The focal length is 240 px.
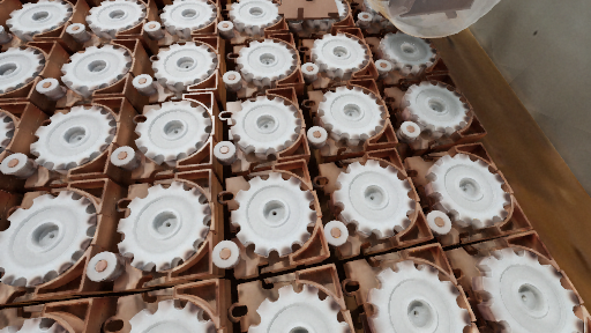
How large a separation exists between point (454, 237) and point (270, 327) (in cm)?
11.0

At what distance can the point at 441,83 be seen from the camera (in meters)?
0.179

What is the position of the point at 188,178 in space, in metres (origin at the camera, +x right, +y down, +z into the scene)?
(-0.064, 0.007, 0.143)

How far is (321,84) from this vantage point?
7.26 inches

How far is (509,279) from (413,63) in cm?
15.5

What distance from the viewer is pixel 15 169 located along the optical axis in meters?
0.133

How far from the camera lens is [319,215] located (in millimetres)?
130

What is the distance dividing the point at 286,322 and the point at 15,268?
128 mm

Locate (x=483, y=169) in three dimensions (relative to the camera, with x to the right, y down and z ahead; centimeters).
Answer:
(11.6, 0.2, 14.8)

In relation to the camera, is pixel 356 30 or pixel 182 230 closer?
pixel 182 230

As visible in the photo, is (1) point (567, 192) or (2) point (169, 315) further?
(1) point (567, 192)

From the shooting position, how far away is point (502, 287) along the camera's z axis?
0.390ft

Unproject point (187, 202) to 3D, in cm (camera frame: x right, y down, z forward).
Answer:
(-5.9, 2.0, 13.0)

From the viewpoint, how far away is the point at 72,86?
161 millimetres

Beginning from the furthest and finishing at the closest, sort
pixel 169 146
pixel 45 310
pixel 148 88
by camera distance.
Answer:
pixel 148 88, pixel 169 146, pixel 45 310

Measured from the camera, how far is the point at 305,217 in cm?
12.9

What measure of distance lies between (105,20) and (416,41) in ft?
0.844

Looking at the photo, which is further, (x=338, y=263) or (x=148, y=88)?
(x=148, y=88)

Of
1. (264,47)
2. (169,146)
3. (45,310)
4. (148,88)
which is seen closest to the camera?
(45,310)

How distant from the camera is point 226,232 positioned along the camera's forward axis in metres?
0.151

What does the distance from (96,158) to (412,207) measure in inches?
7.21

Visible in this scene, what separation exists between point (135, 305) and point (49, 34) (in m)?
0.215

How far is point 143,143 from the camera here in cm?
14.4
